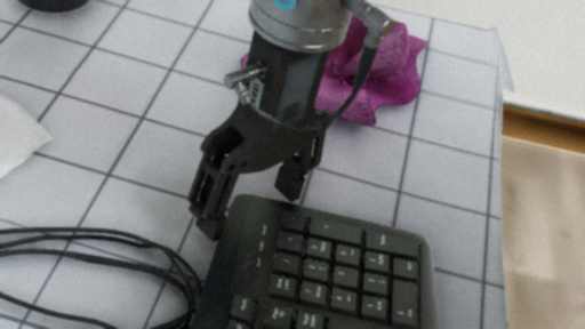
| the point at column 582, row 213 to the coiled black keyboard cable seen at column 161, row 274 dist (centimetres) | 149.2 |
| the point at column 310, row 35 to the point at column 433, row 262 dist (centimetres) | 20.9 |
| the point at column 320, row 170 to the point at column 451, row 147 dist (centimetres) | 11.9 |
| the point at column 186, row 53 to the point at column 215, row 257 dist (centimetres) | 25.6 |
| depth gap the coiled black keyboard cable seen at column 161, row 274 vs the point at column 310, row 35 (centimetres) | 9.0 |
| viewer distance to the point at column 320, row 170 (centimetres) | 66.5 |
| the point at column 215, row 257 depth value (centimetres) | 54.9 |
